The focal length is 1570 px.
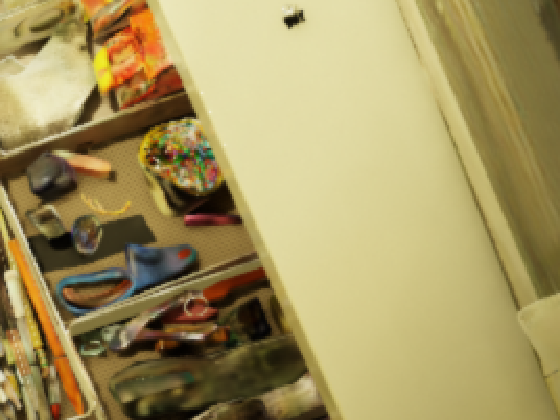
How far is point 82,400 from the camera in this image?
1307 mm

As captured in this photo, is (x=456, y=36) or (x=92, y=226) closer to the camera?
(x=456, y=36)

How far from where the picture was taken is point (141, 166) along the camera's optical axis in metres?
1.338

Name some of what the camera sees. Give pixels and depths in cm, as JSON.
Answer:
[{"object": "pen", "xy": [13, 335], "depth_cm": 127.2}]

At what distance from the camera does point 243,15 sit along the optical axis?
121.8cm

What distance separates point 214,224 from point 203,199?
1.58 inches

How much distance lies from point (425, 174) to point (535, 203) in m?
0.146

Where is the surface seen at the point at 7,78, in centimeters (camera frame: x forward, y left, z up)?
(134.5, 23.4, 11.3)

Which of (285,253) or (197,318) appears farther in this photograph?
(197,318)

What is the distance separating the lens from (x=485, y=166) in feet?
3.757

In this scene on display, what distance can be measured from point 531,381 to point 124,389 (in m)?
0.336

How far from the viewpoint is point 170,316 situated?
4.373ft

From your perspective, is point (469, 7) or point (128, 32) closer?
point (469, 7)

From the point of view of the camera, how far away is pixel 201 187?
1345mm

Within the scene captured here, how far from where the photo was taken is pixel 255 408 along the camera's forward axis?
4.168 ft

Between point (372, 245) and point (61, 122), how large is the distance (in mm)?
322

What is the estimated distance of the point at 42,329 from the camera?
1318 millimetres

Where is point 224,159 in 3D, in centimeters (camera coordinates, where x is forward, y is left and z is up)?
(119.1, 4.2, 3.8)
